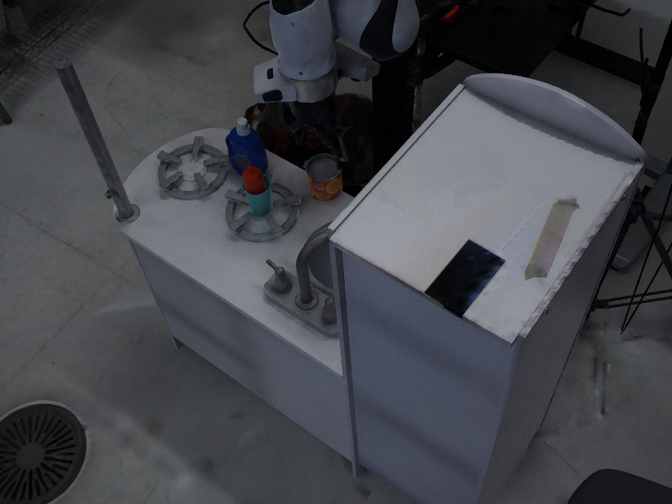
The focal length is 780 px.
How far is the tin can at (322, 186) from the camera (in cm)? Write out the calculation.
True size ≈ 6.2 cm
Endpoints: (308, 187), (342, 185)
Size in the image = √((342 − 308)² + (187 − 185)²) = 34 px
Depth = focal length × true size ÷ size in the image = 780 × 6.2 ÷ 34 = 142.2 cm
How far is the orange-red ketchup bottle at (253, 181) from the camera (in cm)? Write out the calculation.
True size ≈ 5.9 cm
Endpoints: (249, 162), (257, 194)
Size in the image = √((257 − 249)² + (194 − 162)²) = 33 px
Depth = focal length × true size ÷ size in the image = 780 × 5.9 ÷ 33 = 139.5 cm
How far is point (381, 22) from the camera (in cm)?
107.2
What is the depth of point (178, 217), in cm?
141.1
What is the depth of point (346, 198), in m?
1.419
